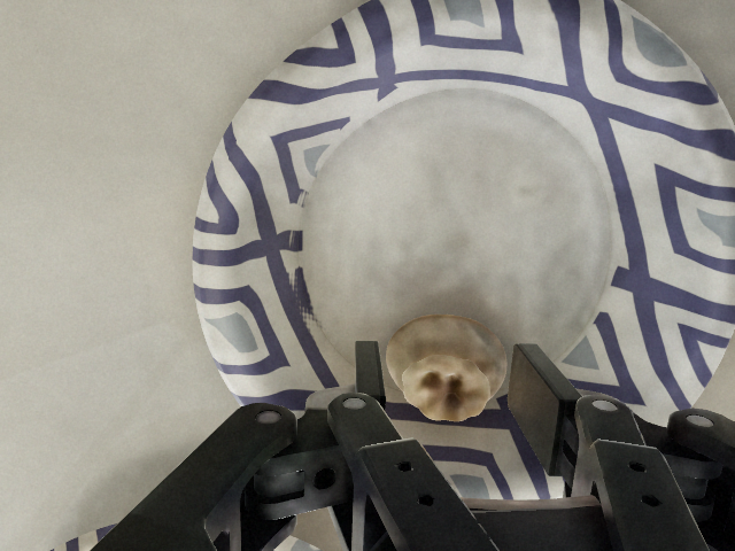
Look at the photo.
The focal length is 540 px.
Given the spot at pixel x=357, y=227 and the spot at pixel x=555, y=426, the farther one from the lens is the spot at pixel x=357, y=227.
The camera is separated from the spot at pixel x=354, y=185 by 171 mm.
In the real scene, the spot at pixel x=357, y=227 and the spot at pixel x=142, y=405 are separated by 100 mm, point to point.
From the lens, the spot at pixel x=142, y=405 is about 193 mm away.
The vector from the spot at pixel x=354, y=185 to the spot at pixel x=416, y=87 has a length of 35 mm.
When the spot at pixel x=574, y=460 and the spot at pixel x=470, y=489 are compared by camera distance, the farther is the spot at pixel x=470, y=489.
